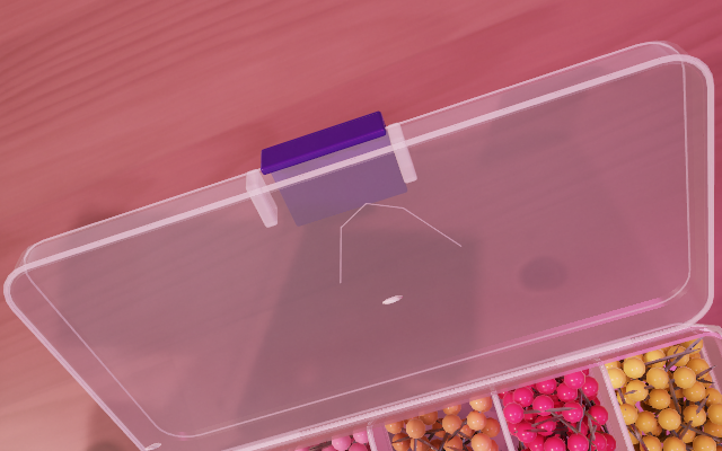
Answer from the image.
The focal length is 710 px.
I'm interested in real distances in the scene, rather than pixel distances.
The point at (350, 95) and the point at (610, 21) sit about 6.5 cm from each other.
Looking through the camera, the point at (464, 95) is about 17.1 cm away.
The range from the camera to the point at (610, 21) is 16.8 cm.
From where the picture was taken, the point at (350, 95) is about 17.5 cm away.
